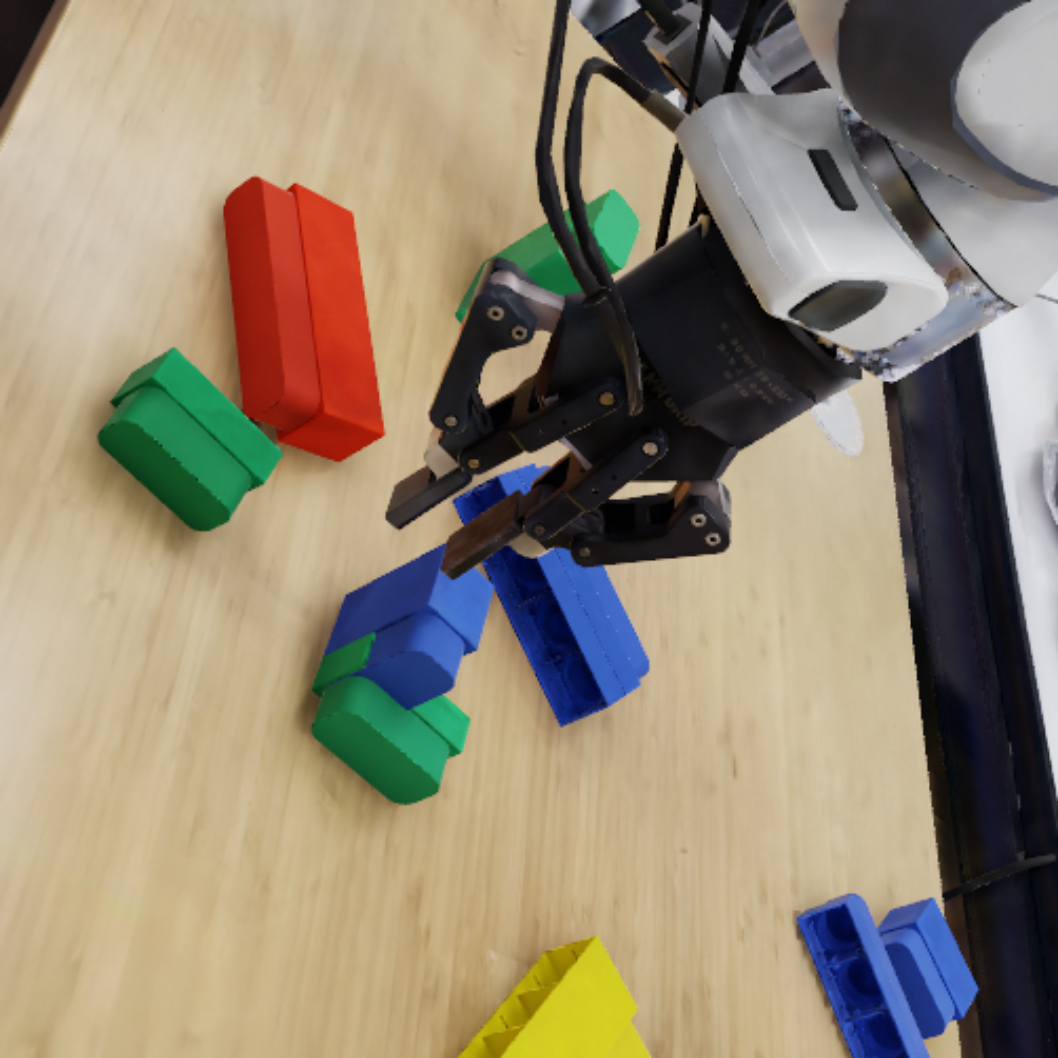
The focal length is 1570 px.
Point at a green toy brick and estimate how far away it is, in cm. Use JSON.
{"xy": [412, 753], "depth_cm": 64.2}
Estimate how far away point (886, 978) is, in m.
0.88
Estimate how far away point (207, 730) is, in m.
0.60
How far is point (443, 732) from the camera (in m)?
0.66
